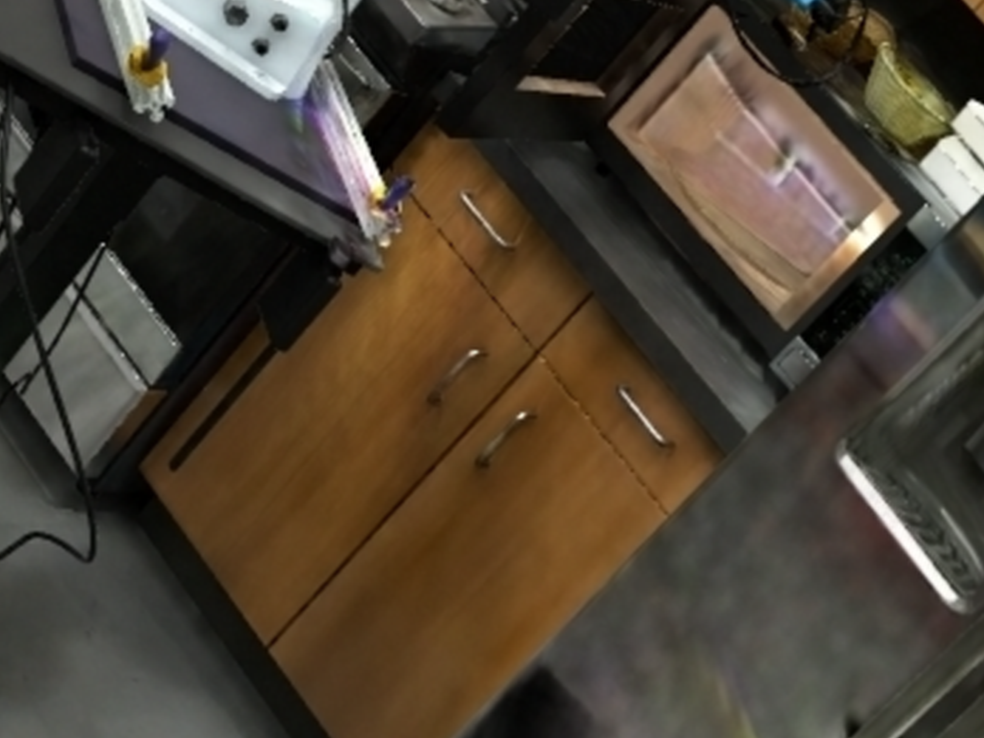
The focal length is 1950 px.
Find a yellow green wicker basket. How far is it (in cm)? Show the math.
Location: (923, 117)
Endpoints: (871, 71), (941, 141)
Span in the image = √((941 - 871)² + (141 - 71)²) = 99 px
Physical span ≈ 13.3 cm
Distance from the camera = focal length · physical span / span in the image = 1950 · 13.3 / 99 = 262.0 cm
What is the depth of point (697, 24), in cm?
258.9
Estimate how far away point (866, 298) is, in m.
2.490
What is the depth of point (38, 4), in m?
1.693
